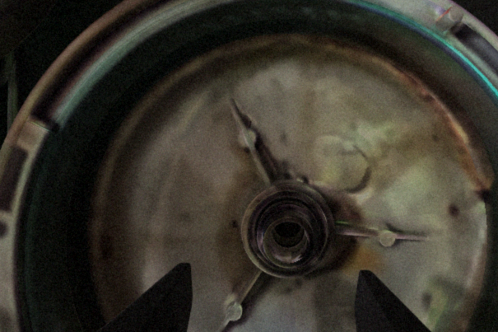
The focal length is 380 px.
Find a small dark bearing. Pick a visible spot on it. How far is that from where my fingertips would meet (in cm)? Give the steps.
Where the fingertips would meet: pixel (274, 284), depth ~ 10.4 cm
Small dark bearing: pixel (295, 259), depth ~ 13.6 cm
Forward = object depth - fingertip depth = 13.6 - 10.4 = 3.2 cm
Right of the fingertips ~ 0.7 cm
Down from the fingertips ~ 0.4 cm
Distance = sqrt(forward**2 + right**2 + down**2) = sqrt(3.2**2 + 0.7**2 + 0.4**2) = 3.3 cm
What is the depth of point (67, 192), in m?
0.141
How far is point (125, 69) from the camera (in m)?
0.135
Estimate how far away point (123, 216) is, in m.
0.159
